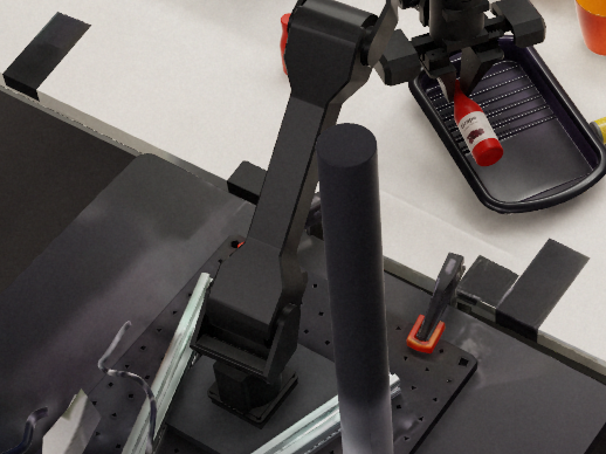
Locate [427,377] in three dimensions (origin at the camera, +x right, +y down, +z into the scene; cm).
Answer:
(12.1, 14.6, 180.5)

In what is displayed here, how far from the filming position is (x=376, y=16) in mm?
1648

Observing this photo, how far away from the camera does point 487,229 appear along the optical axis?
1962 millimetres

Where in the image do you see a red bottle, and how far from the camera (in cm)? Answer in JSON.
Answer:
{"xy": [468, 115], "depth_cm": 196.1}

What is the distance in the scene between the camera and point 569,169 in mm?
2000

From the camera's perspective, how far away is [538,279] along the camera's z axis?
6.287 feet

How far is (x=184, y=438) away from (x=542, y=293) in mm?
402

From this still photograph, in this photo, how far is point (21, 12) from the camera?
2.22 metres

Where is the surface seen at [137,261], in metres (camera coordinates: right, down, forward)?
(-0.172, 0.036, 1.941)

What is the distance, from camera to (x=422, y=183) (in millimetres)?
2009

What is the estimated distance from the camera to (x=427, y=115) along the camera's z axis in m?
2.03

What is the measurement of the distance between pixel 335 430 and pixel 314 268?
0.21m

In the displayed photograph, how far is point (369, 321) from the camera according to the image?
1.15 meters
